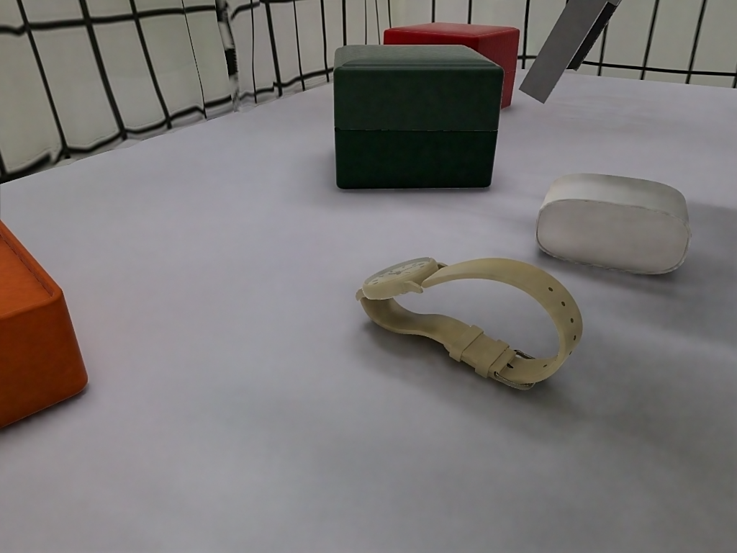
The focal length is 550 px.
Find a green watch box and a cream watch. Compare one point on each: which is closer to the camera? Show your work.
Green watch box: at (378, 129), depth ~ 35.1 cm
Cream watch: at (530, 369), depth ~ 19.6 cm
Depths: 19.6 < 35.1
Answer: cream watch
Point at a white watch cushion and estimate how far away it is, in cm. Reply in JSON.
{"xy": [653, 237], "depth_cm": 26.0}
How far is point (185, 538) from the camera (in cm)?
14.5
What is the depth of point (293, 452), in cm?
17.1
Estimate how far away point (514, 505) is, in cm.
15.4
